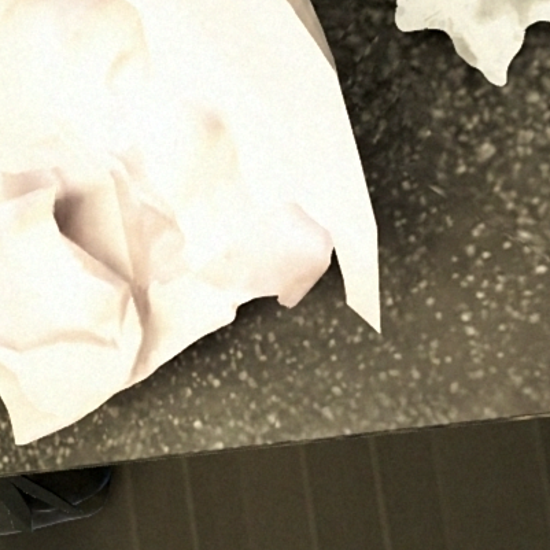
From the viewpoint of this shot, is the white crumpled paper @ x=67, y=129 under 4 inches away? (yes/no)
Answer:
no
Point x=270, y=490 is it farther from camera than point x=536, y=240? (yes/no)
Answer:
yes
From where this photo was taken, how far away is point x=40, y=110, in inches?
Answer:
8.8 inches
